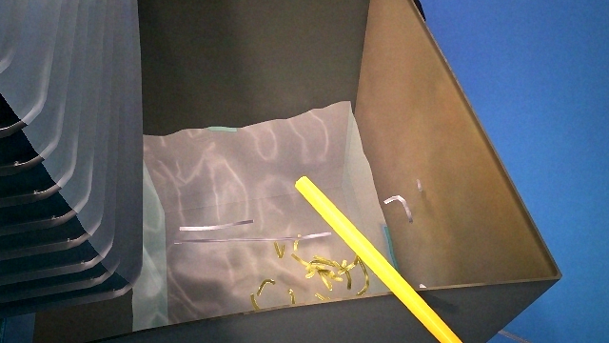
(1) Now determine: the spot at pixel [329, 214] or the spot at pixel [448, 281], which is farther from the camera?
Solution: The spot at pixel [448, 281].
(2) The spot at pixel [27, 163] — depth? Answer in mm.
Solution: 181 mm.
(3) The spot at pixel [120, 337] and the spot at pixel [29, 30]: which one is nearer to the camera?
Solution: The spot at pixel [29, 30].
